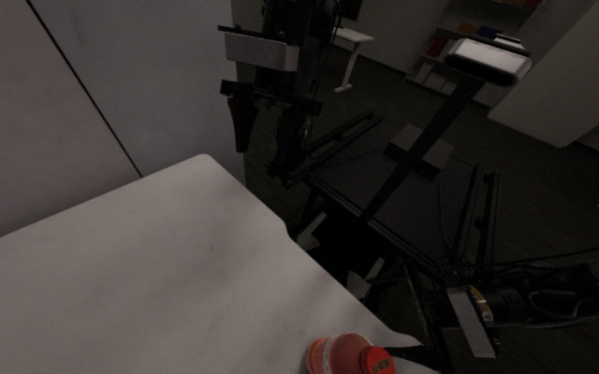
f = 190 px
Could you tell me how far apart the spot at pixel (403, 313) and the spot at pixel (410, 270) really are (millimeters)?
1079 millimeters
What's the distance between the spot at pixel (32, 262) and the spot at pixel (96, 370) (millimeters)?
279 millimeters
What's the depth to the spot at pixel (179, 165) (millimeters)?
636 millimeters
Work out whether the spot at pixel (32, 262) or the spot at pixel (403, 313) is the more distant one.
the spot at pixel (403, 313)
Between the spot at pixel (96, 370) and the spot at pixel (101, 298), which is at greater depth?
the spot at pixel (101, 298)
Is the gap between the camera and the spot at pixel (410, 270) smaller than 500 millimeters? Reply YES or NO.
YES
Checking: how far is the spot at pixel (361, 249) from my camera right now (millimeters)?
983 millimeters
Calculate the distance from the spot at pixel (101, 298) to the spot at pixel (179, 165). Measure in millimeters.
392 millimeters
